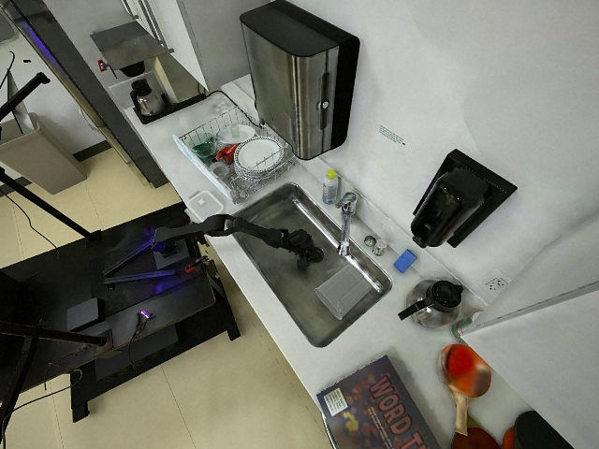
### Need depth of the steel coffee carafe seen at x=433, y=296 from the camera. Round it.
approx. 87 cm

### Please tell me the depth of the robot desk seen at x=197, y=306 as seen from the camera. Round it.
approx. 110 cm

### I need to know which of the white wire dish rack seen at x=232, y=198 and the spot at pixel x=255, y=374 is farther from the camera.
the spot at pixel x=255, y=374

